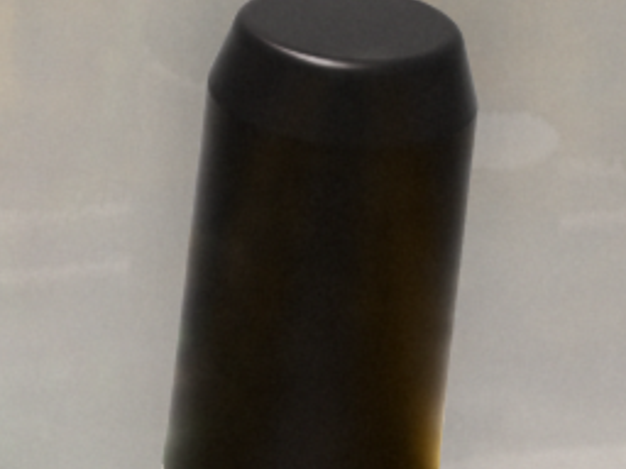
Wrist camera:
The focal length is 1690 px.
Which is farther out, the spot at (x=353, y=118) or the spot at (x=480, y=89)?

the spot at (x=480, y=89)

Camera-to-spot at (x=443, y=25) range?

around 9.1 cm

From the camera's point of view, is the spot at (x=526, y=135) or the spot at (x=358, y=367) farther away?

the spot at (x=526, y=135)

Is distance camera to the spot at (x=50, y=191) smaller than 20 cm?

yep

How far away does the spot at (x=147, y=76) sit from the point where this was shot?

around 12.2 cm

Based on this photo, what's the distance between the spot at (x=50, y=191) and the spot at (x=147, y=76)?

around 1.2 cm

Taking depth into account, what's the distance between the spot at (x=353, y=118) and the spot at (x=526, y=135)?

around 4.5 cm

